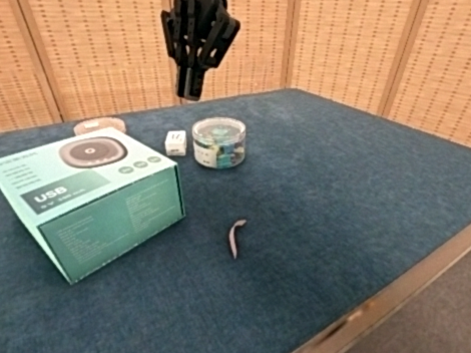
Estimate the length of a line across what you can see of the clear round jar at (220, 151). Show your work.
True size ≈ 9.8 cm
Opposite edges: (194, 153), (244, 151)
Size in pixels = √((244 - 194)² + (153 - 151)²) = 50 px
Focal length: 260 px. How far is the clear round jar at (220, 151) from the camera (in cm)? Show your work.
Depth = focal length × true size / size in pixels = 260 × 9.8 / 50 = 51.0 cm
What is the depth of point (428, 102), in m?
1.11
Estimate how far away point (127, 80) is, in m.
1.12
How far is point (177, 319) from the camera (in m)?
0.28
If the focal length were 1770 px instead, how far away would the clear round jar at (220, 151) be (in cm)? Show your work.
Depth = focal length × true size / size in pixels = 1770 × 9.8 / 50 = 346.9 cm
